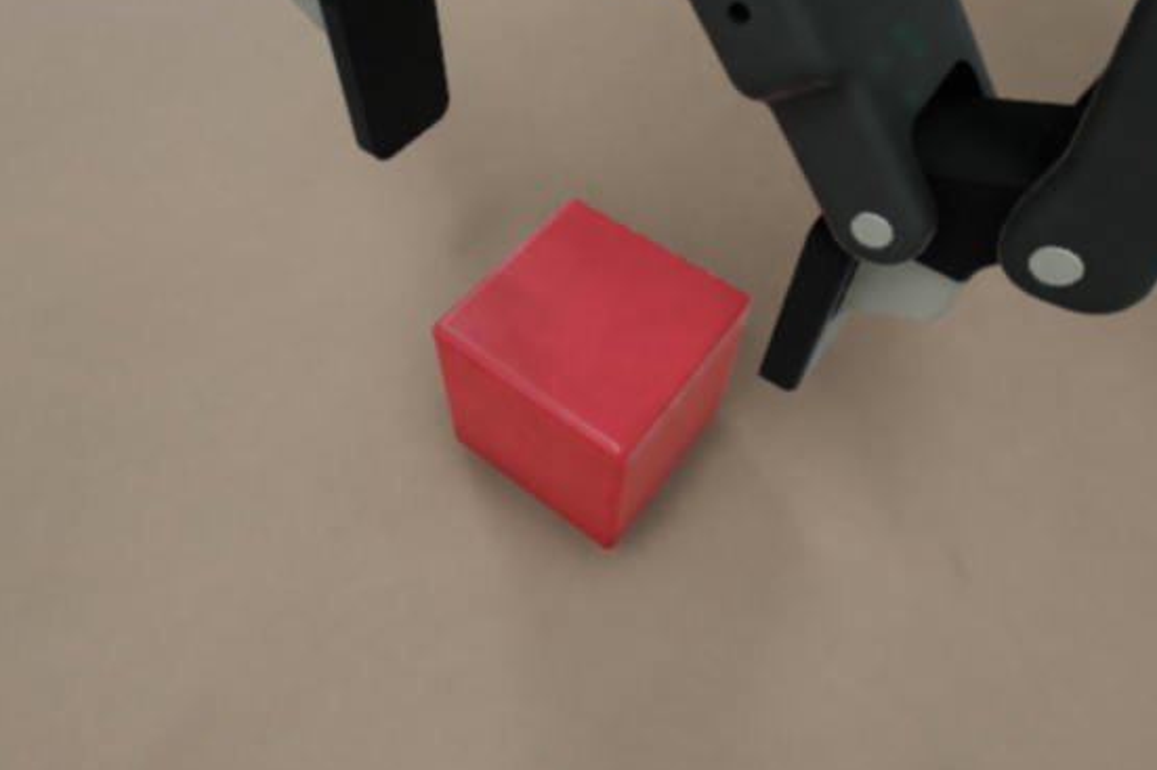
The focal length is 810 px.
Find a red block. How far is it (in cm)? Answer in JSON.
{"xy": [521, 355], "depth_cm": 16.5}
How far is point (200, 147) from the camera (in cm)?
27.5
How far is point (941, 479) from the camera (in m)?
0.203
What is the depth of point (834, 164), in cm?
9.1
